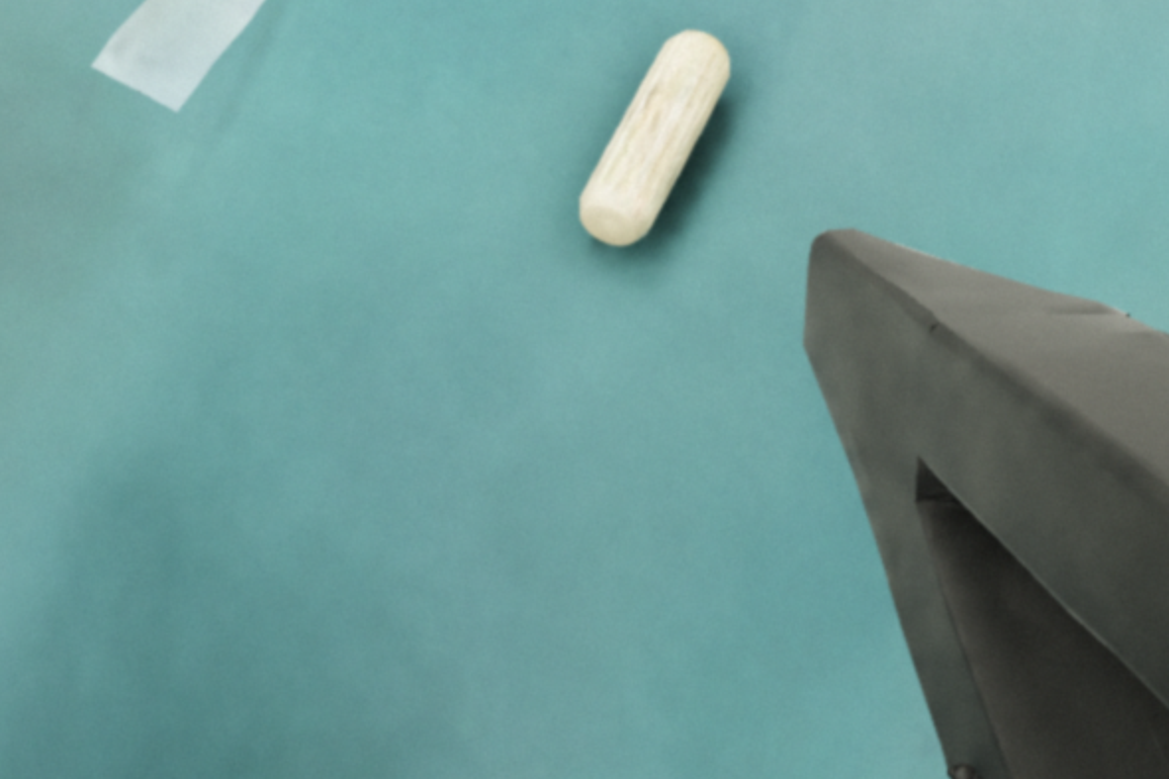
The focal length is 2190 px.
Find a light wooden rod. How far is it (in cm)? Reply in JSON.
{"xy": [651, 113], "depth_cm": 22.0}
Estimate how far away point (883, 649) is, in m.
0.21
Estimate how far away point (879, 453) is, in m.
0.15
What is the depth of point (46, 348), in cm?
20.5
